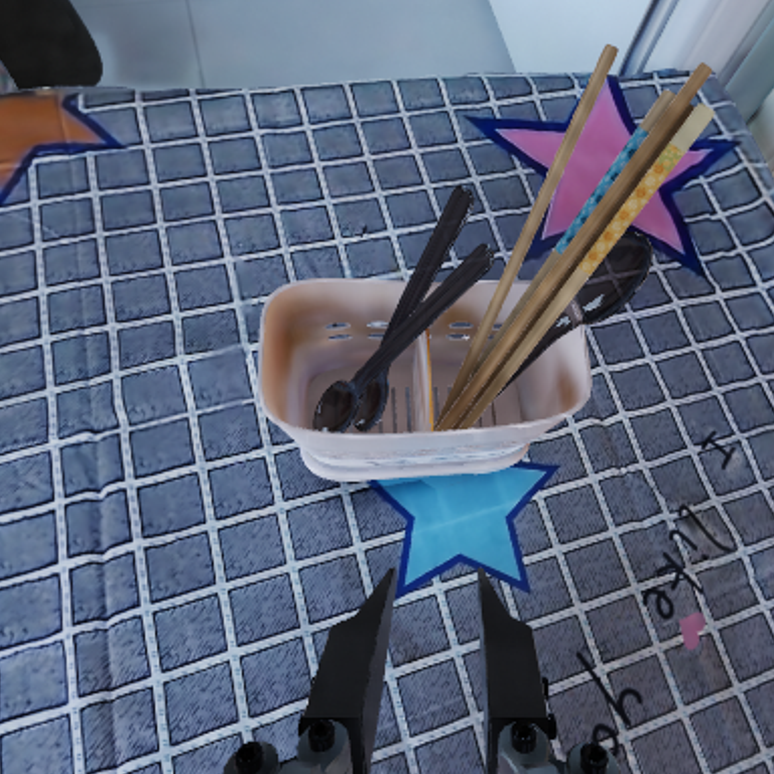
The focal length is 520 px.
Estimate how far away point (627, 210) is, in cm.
23.4
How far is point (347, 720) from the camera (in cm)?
10.8
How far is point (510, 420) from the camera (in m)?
0.371
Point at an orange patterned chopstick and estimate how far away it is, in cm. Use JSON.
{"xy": [629, 206], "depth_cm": 23.3}
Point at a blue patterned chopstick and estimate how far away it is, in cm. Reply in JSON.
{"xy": [621, 164], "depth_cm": 23.7}
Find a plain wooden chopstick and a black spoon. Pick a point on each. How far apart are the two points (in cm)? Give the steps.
Plain wooden chopstick: pixel (601, 65), depth ≈ 21.8 cm
Black spoon: pixel (345, 396), depth ≈ 33.5 cm
Offset in the image plane ≈ 19.4 cm
Depth offset = 33.5 - 21.8 = 11.7 cm
Total distance = sqrt(offset in the image plane^2 + depth offset^2) = sqrt(19.4^2 + 11.7^2) = 22.7 cm
